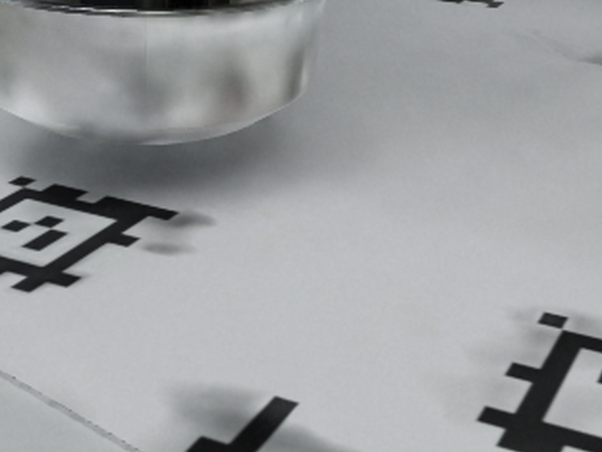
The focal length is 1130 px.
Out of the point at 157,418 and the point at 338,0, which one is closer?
the point at 157,418

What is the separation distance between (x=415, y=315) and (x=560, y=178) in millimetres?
69

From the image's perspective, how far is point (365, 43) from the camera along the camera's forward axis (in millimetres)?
334

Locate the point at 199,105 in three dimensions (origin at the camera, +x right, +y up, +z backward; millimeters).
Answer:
(-18, 22, -207)

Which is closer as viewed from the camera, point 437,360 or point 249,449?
point 249,449

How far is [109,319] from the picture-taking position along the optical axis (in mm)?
187

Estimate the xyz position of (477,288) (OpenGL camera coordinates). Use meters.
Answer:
(0.031, -0.011, -0.196)

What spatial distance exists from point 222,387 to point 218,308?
0.02 m

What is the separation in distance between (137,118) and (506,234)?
73 millimetres

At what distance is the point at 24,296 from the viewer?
0.636 feet

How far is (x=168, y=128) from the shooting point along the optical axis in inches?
8.19

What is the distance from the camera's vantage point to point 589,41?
0.34 metres

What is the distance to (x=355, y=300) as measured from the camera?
0.632 feet

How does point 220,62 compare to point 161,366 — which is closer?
point 161,366

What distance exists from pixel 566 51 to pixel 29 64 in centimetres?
17.8

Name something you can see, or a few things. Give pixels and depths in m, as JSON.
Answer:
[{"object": "metal sink strainer", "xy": [33, 29], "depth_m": 0.200}]

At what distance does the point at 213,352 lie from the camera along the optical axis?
0.18m

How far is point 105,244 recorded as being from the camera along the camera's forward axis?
0.21 meters
